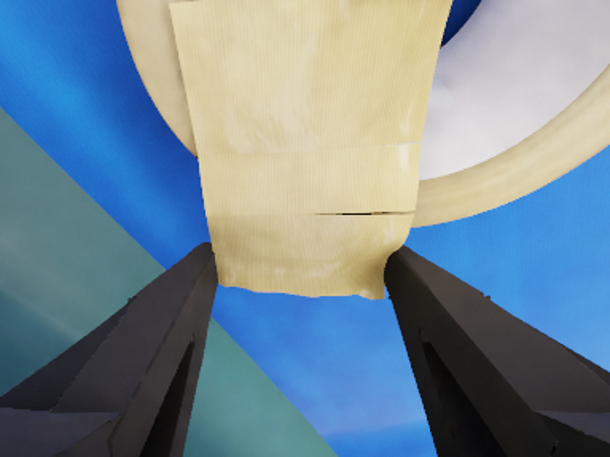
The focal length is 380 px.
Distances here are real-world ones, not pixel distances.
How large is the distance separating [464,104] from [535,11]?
1.01 inches

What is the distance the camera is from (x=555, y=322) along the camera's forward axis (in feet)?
0.827

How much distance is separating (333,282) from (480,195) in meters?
0.043

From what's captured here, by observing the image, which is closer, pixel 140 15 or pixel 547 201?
pixel 140 15

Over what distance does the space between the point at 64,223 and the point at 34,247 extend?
0.046 feet

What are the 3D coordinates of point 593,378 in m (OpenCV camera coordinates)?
(0.043, 0.022, 0.065)

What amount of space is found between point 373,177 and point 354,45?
0.030 meters

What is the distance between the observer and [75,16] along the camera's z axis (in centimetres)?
10.6

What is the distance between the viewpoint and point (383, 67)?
0.230 feet

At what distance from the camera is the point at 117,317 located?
2.83 inches

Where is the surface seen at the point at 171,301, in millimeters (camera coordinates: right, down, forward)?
(-28, 15, 77)

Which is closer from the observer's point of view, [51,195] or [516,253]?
[51,195]

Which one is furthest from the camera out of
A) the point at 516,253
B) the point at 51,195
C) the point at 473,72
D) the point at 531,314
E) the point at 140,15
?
the point at 531,314

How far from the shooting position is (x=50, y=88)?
0.121 meters

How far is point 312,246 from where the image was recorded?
3.85 inches

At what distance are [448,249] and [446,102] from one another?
0.339 feet

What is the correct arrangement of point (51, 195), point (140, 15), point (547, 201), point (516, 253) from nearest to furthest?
point (140, 15) → point (51, 195) → point (547, 201) → point (516, 253)

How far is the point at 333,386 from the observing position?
30.0 cm

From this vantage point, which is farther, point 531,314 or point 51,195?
point 531,314

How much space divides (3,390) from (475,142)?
0.562 feet

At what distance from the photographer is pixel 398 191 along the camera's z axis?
0.089 m

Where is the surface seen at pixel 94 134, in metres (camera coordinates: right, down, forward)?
(-0.081, -0.036, 0.135)

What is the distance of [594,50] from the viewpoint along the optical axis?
0.079 m
